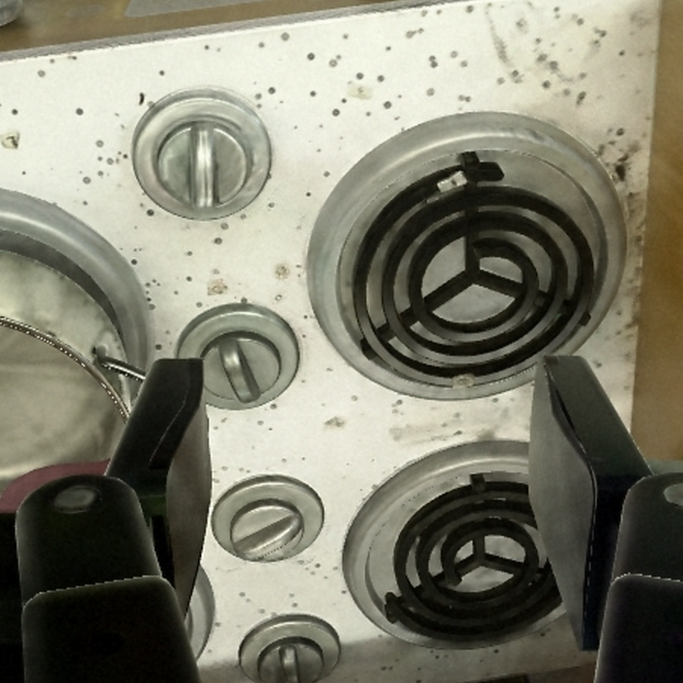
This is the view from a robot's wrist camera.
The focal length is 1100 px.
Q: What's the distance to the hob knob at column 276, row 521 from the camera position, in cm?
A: 51.9 cm
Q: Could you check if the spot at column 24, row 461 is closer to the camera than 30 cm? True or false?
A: False
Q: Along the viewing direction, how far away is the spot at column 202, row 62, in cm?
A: 40.3 cm
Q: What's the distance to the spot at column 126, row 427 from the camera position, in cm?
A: 12.9 cm
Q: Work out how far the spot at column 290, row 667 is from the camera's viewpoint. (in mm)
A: 562 mm
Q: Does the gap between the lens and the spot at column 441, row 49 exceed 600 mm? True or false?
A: False
